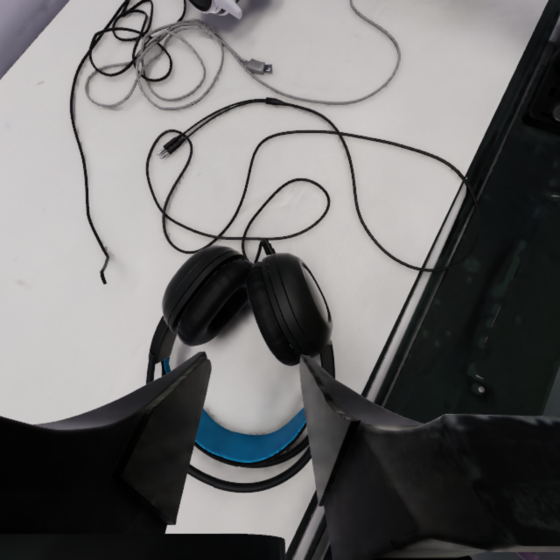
Figure out the distance from the fingertips to the black headphones seen at 198,297. In cm, please. Just the number.
9.9
Robot, how far are your fingertips from the point at 206,68 (cm)? Just the number.
44.8
Ignoring left-right and up-down, how far ahead of the fingers along the gripper's pointing direction is the point at 524,341 (cm)? Just the number.
8.4
How far is the fingertip position from the point at 298,284 (cm)? Just the number.
8.7
Estimate how far the point at 524,341 sits to the left or right of the gripper tips. In cm, please.
right by 27.2
